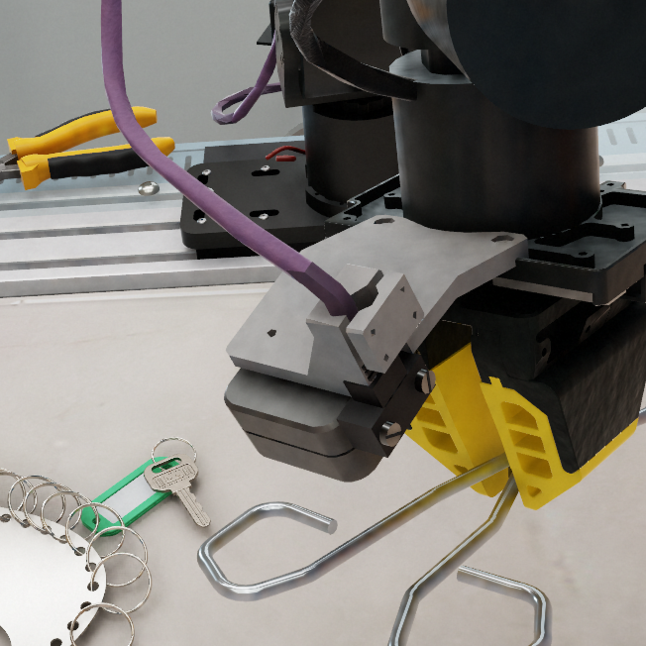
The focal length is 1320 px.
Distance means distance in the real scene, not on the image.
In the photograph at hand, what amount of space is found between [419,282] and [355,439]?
45 mm

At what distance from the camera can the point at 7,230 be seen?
739 mm

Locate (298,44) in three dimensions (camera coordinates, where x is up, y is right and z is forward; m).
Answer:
(0.069, -0.006, 0.331)

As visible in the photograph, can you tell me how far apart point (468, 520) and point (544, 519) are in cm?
3.1

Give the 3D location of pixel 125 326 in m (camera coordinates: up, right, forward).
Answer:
(-0.002, -0.100, 0.663)

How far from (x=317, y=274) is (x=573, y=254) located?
83 millimetres

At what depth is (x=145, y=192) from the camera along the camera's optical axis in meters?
0.75

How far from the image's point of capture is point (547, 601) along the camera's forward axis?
354mm

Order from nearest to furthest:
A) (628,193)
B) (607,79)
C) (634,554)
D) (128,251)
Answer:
(607,79), (628,193), (634,554), (128,251)

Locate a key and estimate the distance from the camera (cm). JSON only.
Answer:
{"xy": [156, 483], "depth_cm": 56.6}

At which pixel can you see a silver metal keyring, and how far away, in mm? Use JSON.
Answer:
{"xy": [36, 606], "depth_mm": 513}

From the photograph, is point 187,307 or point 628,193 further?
point 187,307

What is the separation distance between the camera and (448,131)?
0.36m

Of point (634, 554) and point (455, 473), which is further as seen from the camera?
point (634, 554)

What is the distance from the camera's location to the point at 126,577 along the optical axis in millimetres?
532

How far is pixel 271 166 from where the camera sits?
2.433ft

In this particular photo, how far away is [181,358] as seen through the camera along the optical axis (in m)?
0.64

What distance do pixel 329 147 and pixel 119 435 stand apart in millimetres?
186

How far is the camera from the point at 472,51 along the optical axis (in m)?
0.28
